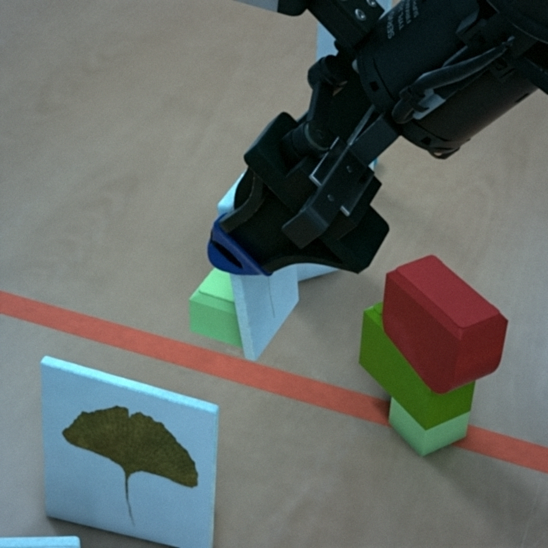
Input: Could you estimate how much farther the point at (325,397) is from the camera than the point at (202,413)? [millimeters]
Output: 151 millimeters, approximately.
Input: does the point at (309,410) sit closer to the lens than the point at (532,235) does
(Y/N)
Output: Y
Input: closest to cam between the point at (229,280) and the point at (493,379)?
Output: The point at (229,280), I think.
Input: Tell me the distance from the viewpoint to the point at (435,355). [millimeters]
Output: The camera is 658 millimeters from the point at (435,355).
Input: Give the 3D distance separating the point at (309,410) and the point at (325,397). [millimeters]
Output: 15 millimeters
